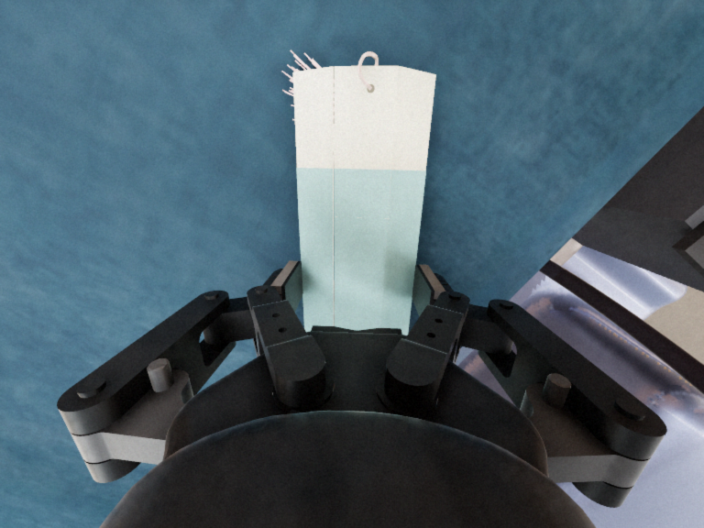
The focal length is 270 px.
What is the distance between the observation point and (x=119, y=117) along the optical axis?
158 mm

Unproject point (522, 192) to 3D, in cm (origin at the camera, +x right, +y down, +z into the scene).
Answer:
(10.9, -4.5, 17.0)

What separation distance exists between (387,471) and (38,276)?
0.293 meters

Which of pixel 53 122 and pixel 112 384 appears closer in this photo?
pixel 112 384

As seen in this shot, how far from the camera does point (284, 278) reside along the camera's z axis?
12.9 centimetres

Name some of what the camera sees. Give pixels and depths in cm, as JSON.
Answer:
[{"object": "green cream strip", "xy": [391, 125], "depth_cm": 12.0}]

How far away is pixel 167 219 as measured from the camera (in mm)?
180

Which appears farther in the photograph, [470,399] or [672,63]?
[672,63]

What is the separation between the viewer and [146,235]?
0.606 ft

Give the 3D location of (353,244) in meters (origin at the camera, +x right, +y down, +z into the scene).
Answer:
(0.001, -0.010, 0.139)

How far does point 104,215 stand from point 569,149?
302mm

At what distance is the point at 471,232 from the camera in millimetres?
180

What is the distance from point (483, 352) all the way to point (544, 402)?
0.127 ft

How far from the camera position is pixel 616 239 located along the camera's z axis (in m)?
0.285

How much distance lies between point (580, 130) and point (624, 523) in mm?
360

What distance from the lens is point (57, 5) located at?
139 millimetres

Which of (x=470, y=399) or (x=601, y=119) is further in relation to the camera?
(x=601, y=119)

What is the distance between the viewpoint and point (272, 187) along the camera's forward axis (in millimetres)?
171
